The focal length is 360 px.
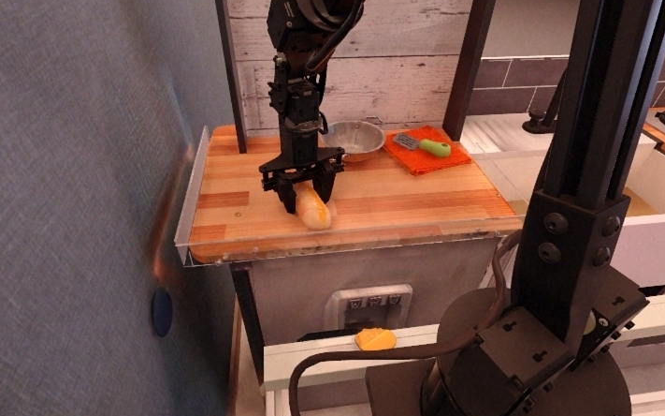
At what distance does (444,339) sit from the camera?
0.212 meters

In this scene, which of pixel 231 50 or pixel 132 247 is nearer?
pixel 132 247

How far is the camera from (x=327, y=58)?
31.3 centimetres

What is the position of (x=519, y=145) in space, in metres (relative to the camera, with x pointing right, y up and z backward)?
(0.295, 0.099, -0.575)

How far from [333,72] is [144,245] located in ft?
1.129

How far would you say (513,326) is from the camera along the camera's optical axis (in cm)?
16.7

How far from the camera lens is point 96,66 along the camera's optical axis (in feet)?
1.169

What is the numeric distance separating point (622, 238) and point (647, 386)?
56.2 cm

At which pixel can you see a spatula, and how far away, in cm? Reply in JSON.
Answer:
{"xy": [444, 152], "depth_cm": 51.9}

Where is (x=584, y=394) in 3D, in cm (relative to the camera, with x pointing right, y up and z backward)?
(13.1, -9.7, -19.1)

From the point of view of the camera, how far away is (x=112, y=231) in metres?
0.351

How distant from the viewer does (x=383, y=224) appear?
0.430 metres

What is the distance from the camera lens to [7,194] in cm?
23.0

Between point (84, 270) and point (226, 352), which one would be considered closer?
point (84, 270)

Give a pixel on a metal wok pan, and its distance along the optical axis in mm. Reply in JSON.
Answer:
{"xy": [339, 135], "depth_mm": 563}

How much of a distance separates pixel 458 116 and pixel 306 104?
303 mm

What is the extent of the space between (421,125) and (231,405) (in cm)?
61.9

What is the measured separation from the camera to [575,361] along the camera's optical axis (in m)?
0.194

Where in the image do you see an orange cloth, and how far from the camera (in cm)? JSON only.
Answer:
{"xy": [420, 164], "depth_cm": 51.7}

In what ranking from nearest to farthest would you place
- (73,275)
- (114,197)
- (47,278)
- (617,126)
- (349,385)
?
(617,126) < (47,278) < (73,275) < (114,197) < (349,385)
